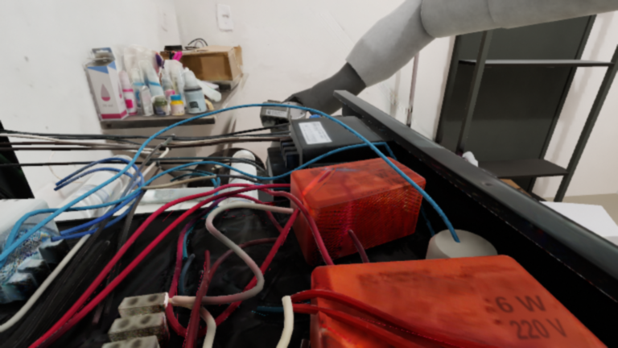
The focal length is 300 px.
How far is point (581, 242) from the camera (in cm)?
9.0
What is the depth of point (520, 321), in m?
0.075
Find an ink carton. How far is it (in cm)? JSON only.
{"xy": [105, 76], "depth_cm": 70.0}
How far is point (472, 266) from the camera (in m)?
0.093
